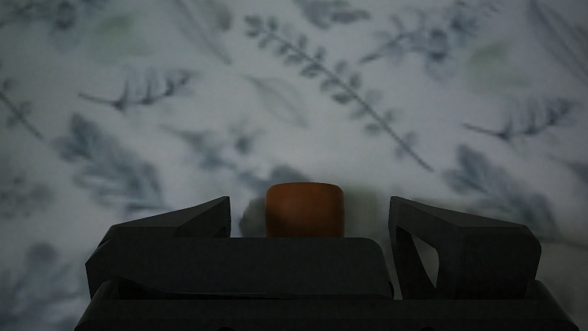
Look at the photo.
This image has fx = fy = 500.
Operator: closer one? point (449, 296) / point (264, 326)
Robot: point (264, 326)
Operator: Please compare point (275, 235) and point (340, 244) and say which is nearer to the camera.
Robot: point (340, 244)
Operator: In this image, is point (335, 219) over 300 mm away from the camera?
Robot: no
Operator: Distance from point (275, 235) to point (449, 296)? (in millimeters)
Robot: 71 mm
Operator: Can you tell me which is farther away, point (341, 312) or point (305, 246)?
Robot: point (305, 246)
